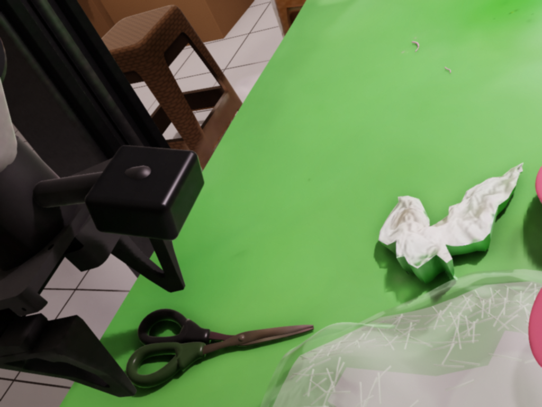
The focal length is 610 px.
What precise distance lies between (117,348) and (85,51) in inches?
16.01

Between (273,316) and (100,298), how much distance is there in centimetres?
128.8

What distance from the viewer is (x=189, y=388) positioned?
373 mm

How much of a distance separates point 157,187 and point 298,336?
0.148 m

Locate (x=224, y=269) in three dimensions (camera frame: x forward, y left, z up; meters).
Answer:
(0.443, 0.034, -0.048)

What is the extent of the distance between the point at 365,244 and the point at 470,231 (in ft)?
0.238

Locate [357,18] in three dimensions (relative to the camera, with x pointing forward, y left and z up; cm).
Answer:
(66.5, -9.5, 20.2)

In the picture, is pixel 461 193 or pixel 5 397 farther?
pixel 5 397

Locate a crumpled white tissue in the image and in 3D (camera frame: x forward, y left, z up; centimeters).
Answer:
(418, 239), at (36.0, -8.8, -2.1)

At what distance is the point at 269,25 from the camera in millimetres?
2500

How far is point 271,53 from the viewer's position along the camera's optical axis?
2286mm

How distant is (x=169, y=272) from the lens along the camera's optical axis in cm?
39.7

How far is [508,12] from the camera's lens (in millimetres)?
546

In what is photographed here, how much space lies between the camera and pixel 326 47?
2.108ft

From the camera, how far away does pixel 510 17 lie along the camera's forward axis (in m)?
0.539

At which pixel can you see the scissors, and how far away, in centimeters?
(182, 342), 39.7 centimeters

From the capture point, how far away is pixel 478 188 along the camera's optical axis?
1.250 ft

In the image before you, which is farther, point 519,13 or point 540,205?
point 519,13

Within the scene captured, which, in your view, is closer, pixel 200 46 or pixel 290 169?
pixel 290 169
